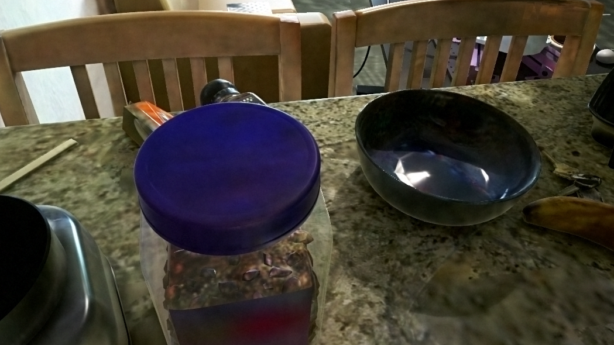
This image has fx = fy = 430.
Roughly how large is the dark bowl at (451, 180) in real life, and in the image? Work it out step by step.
True span: about 17.8 cm
Edges: (355, 143), (540, 174)
Span in pixels = sqrt((540 - 355)^2 + (174 - 143)^2) = 188 px
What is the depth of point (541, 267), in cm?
40.1
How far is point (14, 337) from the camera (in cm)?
25.4
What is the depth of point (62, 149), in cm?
52.3
